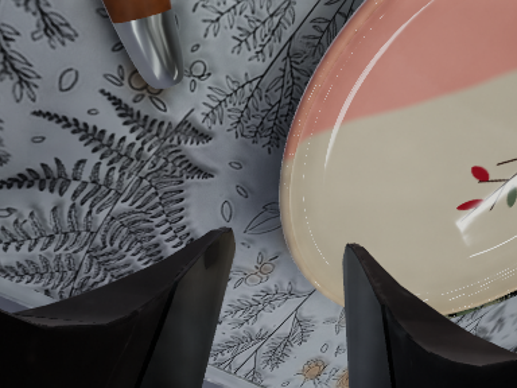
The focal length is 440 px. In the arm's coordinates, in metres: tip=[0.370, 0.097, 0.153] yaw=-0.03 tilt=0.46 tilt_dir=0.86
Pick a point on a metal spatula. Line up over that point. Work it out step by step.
Metal spatula: at (139, 22)
Going straight down, the gripper lands at: (249, 132)
Error right in the image: about -0.044 m
Error up in the image: about 0.051 m
Image right, in the arm's axes = (cos(yaw), sin(yaw)) = (cos(-0.03), sin(-0.03)) = (1.000, -0.030)
Image up, in the arm's axes = (-sin(yaw), cos(yaw)) = (0.030, 1.000)
Move = error right * image right + error up * image up = -0.044 * (1.000, -0.030) + 0.051 * (0.030, 1.000) = (-0.042, 0.052) m
New position = tip + move = (0.370, 0.097) + (-0.042, 0.052) = (0.328, 0.149) m
Distance to move = sqrt((-0.042)^2 + 0.052^2) = 0.067 m
Already lined up (within 0.02 m)? 0.067 >= 0.02, so no
